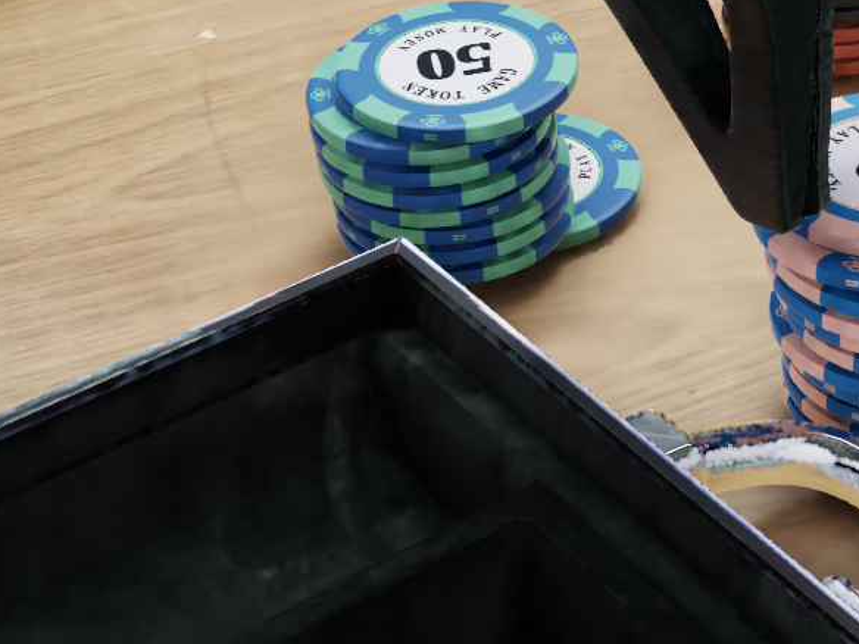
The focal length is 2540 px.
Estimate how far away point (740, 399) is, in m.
0.389
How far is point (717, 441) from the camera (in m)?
0.352
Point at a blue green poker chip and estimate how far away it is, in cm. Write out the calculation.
Location: (442, 66)
Edges: (333, 72), (579, 72)
Size in the image = 579 - 333 = 246 px
Physical size ≈ 4.0 cm
Depth = focal length × physical size / size in the image = 2540 × 4.0 / 246 = 41.3 cm
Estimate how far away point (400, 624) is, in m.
0.326
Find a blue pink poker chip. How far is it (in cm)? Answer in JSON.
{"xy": [783, 247], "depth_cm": 36.1}
